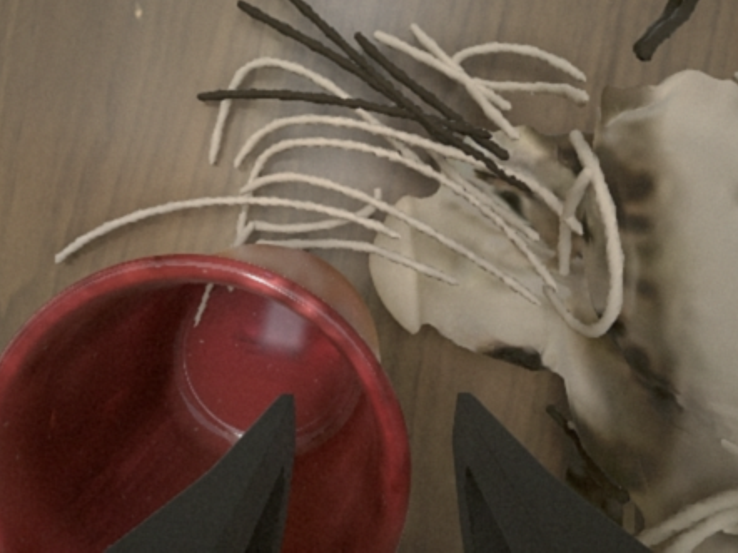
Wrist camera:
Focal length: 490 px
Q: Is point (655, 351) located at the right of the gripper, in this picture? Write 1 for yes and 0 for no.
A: 1
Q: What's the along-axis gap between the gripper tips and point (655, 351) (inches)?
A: 0.6 inches
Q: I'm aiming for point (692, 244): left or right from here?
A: Right
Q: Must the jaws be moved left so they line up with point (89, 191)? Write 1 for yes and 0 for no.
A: 1
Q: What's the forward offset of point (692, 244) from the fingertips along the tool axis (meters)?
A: 0.011 meters
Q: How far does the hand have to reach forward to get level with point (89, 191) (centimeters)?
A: 8.0 centimeters
